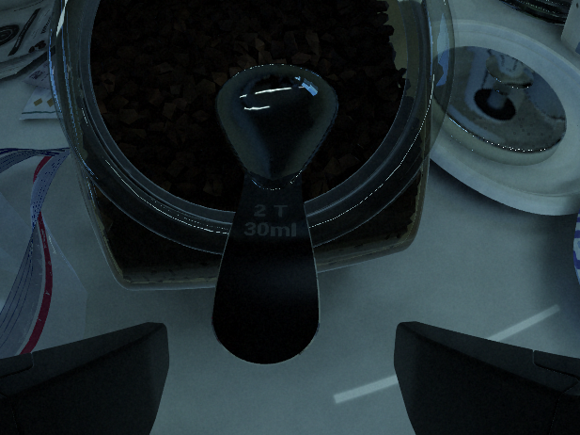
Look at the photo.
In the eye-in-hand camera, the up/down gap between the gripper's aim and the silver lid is 74 mm up.
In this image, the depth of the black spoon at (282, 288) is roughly 109 mm.
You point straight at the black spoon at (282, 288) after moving 0 mm to the right and 7 mm up.
